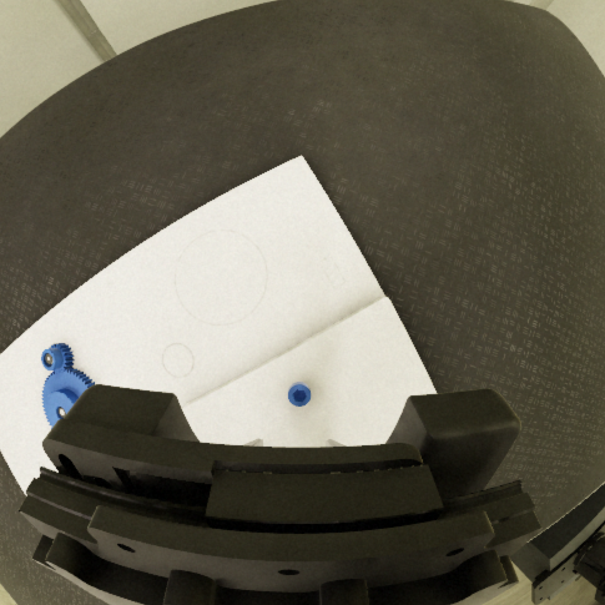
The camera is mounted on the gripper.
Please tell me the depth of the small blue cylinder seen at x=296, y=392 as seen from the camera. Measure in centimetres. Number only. 17.3
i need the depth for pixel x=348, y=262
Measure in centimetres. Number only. 20.1
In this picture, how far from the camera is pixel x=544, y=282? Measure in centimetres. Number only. 21.2
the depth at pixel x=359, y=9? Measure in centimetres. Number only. 21.8
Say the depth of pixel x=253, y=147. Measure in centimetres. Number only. 20.8
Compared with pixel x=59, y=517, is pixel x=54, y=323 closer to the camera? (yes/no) No.
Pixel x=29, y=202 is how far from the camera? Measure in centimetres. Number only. 20.0
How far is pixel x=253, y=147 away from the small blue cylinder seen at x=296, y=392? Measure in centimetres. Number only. 17.0
